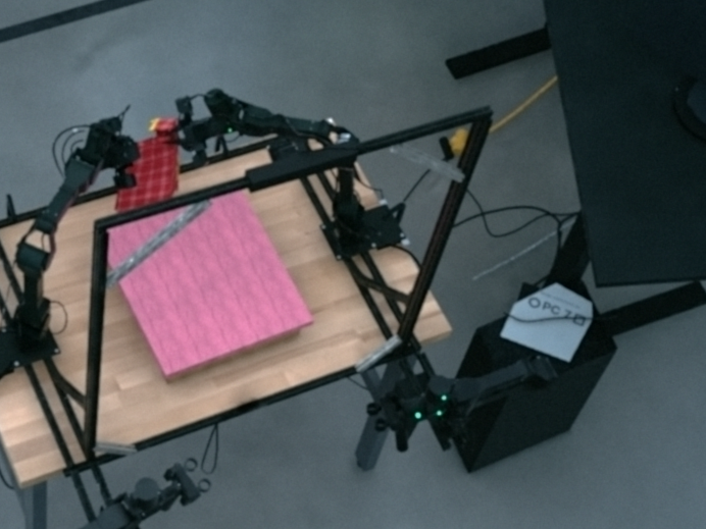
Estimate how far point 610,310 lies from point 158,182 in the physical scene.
about 6.2 feet
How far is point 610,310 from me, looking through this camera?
about 18.8 feet
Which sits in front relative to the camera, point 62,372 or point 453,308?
point 62,372
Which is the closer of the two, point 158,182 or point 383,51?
point 158,182
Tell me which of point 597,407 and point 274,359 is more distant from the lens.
point 597,407
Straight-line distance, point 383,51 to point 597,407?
about 5.1 feet
